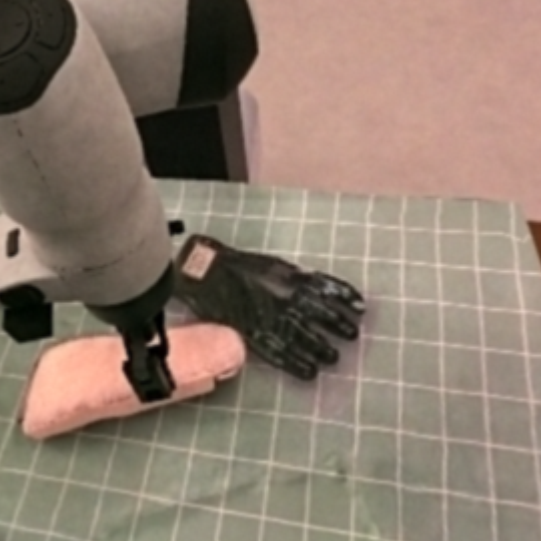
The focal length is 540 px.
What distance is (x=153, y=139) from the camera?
2.793 feet

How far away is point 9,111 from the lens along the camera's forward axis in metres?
0.216

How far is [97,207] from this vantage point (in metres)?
0.271

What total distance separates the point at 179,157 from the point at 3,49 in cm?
67.3

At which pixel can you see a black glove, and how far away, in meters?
(267, 305), 0.572 meters

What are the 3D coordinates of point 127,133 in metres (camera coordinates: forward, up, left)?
(0.268, 0.069, 0.075)

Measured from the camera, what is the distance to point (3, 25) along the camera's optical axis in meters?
0.222

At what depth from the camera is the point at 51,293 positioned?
1.103 feet

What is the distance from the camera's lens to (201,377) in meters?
0.512

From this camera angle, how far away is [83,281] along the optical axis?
320mm

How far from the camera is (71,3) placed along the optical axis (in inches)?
9.11

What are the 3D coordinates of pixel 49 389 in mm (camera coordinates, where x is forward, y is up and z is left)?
(523, -121, 228)

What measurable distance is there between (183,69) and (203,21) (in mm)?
28
